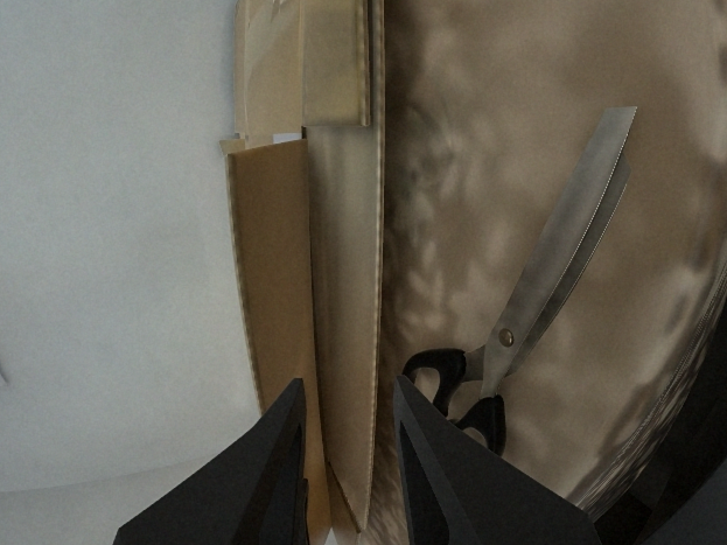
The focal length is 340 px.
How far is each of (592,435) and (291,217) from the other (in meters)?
0.171

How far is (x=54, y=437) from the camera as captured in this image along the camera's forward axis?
1.357 ft

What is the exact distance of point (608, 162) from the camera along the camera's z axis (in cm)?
6.6

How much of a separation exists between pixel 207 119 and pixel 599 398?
50.6cm

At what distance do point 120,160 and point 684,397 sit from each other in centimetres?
69.8

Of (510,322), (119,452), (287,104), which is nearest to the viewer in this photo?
(510,322)

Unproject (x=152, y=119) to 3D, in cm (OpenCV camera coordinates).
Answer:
(-28.6, -21.3, 36.4)

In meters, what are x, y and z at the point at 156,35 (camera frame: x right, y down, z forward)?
(-0.275, -0.327, 0.316)

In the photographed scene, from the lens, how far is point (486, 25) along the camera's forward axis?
8.6 centimetres

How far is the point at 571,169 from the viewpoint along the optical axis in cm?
7.8

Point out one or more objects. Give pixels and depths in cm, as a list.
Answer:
- black handled scissors (573, 210): 7.9 cm

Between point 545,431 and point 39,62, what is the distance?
621 millimetres

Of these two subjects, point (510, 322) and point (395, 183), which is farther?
point (395, 183)

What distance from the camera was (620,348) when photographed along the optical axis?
7.3 centimetres

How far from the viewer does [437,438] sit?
0.212ft

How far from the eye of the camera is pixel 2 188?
0.265 m

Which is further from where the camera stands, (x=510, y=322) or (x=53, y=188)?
(x=53, y=188)

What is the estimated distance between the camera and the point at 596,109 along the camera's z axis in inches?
2.58
